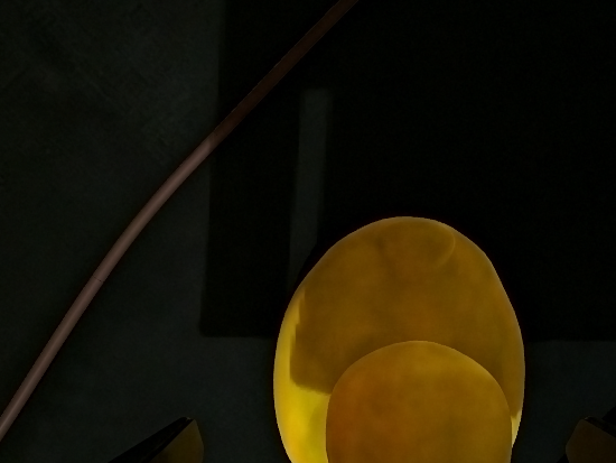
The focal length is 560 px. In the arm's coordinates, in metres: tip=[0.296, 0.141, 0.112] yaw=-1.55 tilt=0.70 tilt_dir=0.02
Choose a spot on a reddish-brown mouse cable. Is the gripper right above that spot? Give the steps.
Reddish-brown mouse cable: at (62, 335)
Spot straight below the gripper: (373, 384)
Error right in the picture: about -0.082 m
Error up in the picture: about 0.014 m
Picture right, in the arm's axes = (cos(yaw), sin(yaw)) = (cos(-1.55), sin(-1.55)) = (0.021, -1.000)
Picture up, in the arm's axes = (-sin(yaw), cos(yaw)) = (1.000, 0.021)
Move = error right * picture right + error up * picture up = -0.082 * (0.021, -1.000) + 0.014 * (1.000, 0.021) = (0.012, 0.082) m
Goal = tip + move = (0.296, 0.141) + (0.012, 0.082) = (0.308, 0.223) m
Length of the move = sqrt(0.012^2 + 0.082^2) = 0.083 m
Lined up (within 0.02 m)? 0.083 >= 0.02, so no
